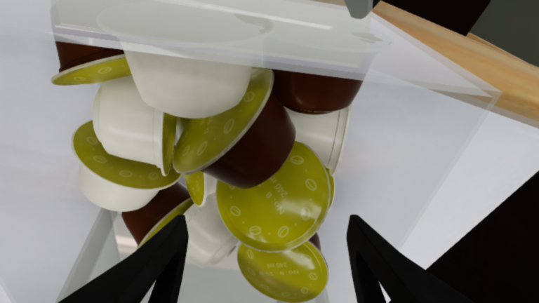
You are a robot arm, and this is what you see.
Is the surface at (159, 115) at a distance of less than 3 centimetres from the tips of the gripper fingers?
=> no
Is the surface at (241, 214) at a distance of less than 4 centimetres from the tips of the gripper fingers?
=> yes
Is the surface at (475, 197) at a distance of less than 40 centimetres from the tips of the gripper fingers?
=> yes
